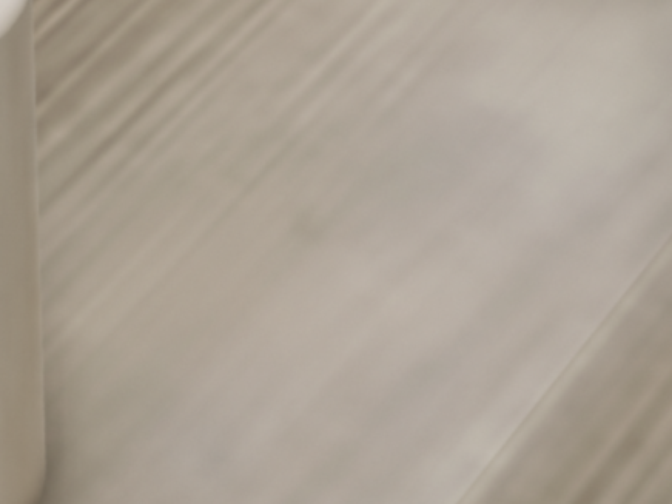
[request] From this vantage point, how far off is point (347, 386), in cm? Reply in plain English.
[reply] I'd estimate 43.7 centimeters.
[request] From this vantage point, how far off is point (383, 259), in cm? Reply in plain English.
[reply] I'd estimate 45.2 centimeters.
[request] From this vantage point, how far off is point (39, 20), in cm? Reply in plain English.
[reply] I'd estimate 47.9 centimeters.
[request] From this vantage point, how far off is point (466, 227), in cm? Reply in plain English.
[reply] I'd estimate 45.6 centimeters.
